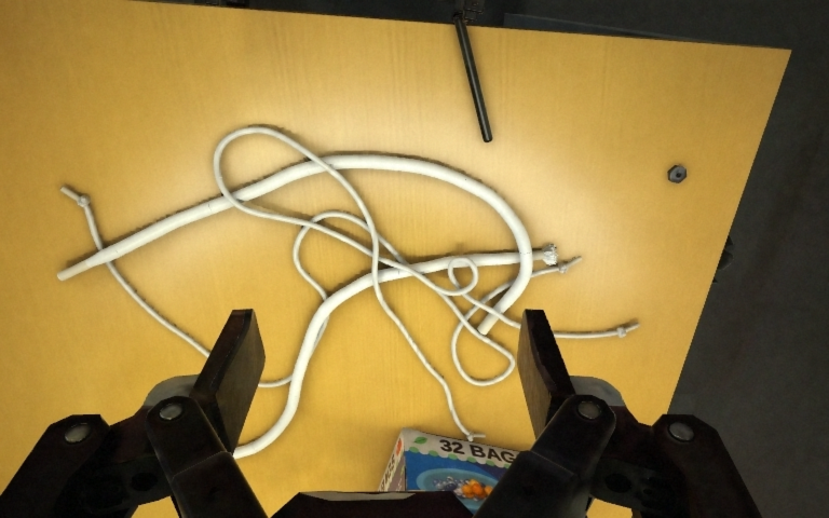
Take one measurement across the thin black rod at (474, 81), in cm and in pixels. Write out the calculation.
Actual span ≈ 12.3 cm
Endpoints: (458, 15), (489, 142)
Span in the image = √((489 - 458)² + (142 - 15)²) = 131 px
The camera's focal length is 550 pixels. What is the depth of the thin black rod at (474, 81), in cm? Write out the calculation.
Depth = focal length × actual span / span in the image = 550 × 12.3 / 131 = 51.6 cm
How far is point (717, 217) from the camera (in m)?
0.628
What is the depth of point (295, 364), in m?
0.670
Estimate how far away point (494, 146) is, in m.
0.572
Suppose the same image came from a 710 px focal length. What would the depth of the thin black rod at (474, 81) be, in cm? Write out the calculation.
Depth = focal length × actual span / span in the image = 710 × 12.3 / 131 = 66.7 cm
